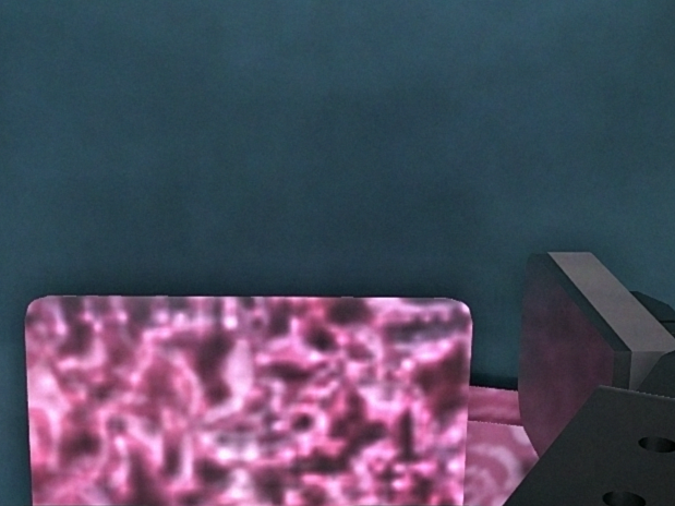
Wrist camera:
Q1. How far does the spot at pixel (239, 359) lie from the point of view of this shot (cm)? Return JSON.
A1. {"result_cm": 16.4}

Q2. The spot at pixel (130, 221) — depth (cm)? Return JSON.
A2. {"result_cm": 16.6}

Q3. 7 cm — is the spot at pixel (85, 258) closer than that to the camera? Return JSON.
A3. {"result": false}

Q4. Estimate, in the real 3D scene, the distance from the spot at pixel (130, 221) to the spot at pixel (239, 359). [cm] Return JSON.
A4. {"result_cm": 2.3}

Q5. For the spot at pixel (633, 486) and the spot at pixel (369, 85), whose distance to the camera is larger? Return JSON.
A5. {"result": "spot at pixel (369, 85)"}

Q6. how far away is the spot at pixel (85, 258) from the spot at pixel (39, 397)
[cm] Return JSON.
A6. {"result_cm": 1.9}

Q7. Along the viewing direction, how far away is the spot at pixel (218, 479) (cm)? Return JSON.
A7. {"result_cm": 16.8}

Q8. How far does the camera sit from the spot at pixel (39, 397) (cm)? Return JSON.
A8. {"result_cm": 16.4}

